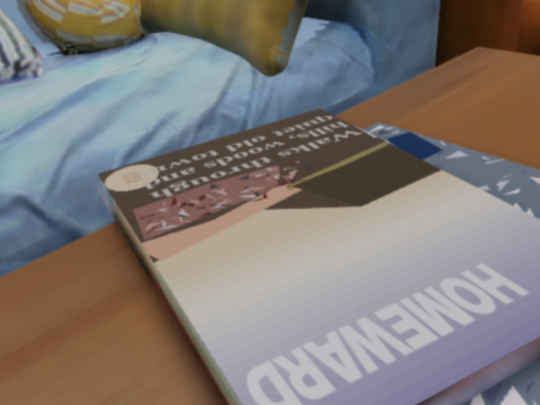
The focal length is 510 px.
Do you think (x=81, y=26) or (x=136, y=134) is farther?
(x=81, y=26)

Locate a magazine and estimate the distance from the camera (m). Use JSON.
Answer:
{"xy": [372, 250], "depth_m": 0.287}

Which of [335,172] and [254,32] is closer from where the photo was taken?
[335,172]

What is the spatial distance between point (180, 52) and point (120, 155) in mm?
314

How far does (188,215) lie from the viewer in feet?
1.067

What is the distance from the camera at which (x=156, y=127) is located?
0.636 meters

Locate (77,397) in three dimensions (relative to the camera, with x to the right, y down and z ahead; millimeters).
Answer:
(-88, 88, 237)

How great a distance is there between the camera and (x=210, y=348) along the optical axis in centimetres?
23.5

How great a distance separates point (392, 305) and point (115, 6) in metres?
0.835

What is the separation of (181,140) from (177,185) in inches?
11.92

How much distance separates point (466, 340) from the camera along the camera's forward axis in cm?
23.4

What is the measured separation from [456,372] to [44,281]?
22.7 centimetres

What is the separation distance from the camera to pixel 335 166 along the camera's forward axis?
36.8 centimetres

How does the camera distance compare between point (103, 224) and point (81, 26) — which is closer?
point (103, 224)

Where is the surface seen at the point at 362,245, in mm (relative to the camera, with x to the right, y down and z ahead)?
(50, 22, 292)

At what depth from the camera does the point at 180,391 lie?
238 millimetres

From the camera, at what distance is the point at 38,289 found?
0.299 metres

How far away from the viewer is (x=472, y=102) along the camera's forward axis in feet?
1.596
